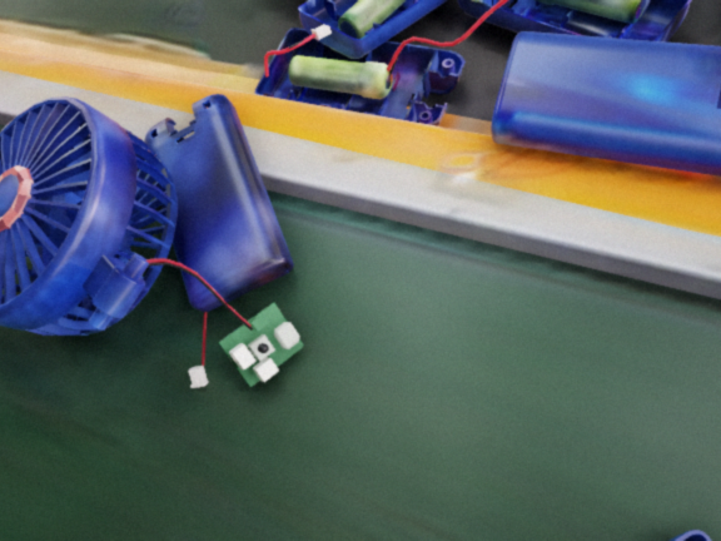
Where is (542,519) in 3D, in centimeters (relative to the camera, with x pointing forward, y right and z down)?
(17.7, 5.4, 7.4)

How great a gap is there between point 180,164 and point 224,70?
8.9cm

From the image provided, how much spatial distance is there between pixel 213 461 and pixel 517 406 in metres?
0.106

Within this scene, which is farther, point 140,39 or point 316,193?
point 140,39

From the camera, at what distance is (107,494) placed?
0.674ft

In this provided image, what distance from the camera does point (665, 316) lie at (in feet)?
0.642

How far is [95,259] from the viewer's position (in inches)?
7.49

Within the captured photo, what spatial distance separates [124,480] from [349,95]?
190 millimetres

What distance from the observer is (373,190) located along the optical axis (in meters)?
0.226

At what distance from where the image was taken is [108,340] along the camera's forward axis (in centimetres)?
23.3

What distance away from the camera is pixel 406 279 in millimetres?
220

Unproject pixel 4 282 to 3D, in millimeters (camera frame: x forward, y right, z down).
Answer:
(191, -119, 4)

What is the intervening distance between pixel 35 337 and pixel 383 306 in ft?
0.485

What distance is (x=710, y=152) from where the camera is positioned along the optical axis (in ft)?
0.625

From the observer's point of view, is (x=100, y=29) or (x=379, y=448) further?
(x=100, y=29)

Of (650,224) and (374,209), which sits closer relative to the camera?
(650,224)

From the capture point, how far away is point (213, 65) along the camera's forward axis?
0.304 meters
